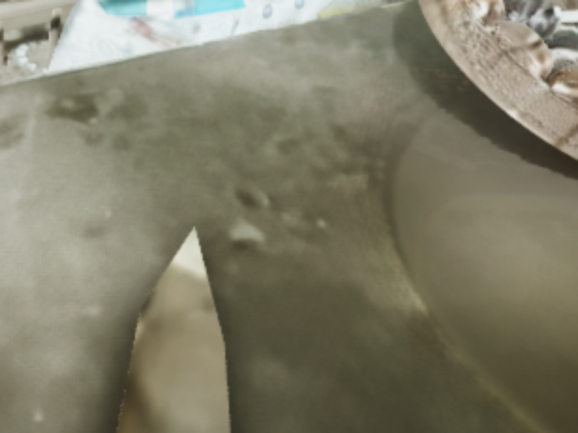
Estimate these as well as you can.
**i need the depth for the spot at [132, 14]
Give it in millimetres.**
795 millimetres

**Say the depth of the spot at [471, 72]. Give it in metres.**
0.249 metres

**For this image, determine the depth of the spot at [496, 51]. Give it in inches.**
9.5 inches

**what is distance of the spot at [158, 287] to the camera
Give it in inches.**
7.9 inches

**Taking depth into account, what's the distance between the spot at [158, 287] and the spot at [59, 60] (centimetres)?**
67.4 centimetres

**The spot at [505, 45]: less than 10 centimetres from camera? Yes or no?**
no

